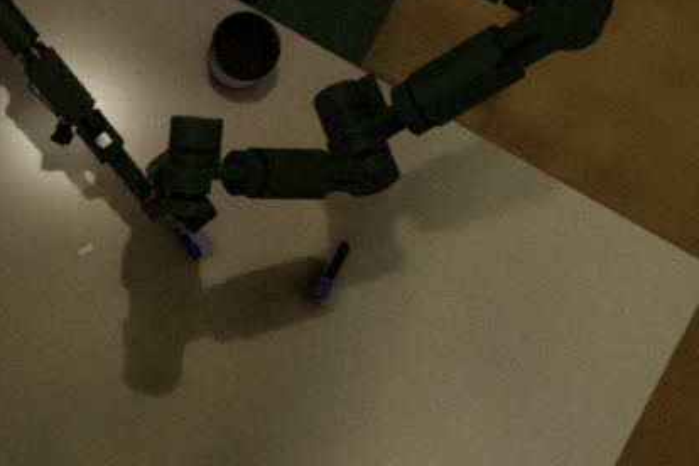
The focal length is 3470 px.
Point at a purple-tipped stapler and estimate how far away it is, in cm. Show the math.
Location: (321, 296)
Opposite edges: (314, 305), (346, 241)
Span in pixels = √((346 - 314)² + (305 - 241)²) = 72 px
Actual span ≈ 9.5 cm
Depth = focal length · actual span / span in pixels = 3470 · 9.5 / 72 = 457.8 cm
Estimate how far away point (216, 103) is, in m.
4.613
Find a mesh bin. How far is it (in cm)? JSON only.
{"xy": [228, 63], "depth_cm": 461.9}
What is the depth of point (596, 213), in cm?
465.7
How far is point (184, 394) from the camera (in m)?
4.557
